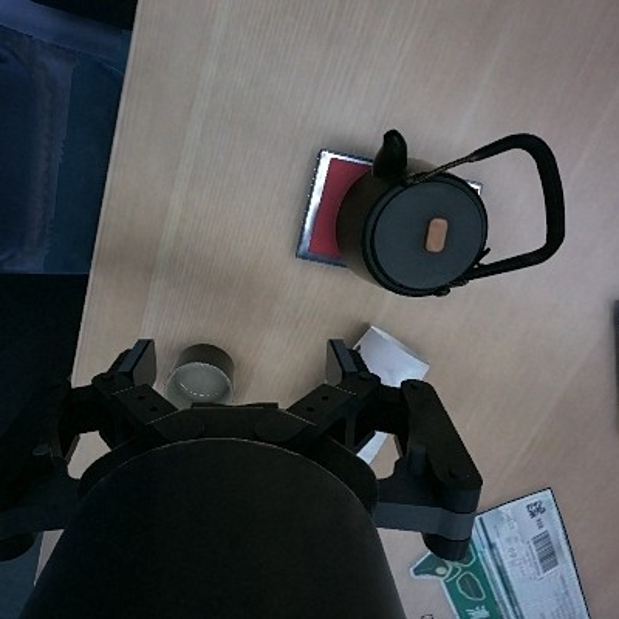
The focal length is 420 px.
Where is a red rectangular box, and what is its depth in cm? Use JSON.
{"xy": [339, 169], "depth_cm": 30.4}
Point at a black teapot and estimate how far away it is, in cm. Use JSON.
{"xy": [355, 229], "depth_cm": 27.4}
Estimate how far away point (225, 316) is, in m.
0.356
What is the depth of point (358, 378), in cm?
16.3
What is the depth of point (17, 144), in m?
0.415
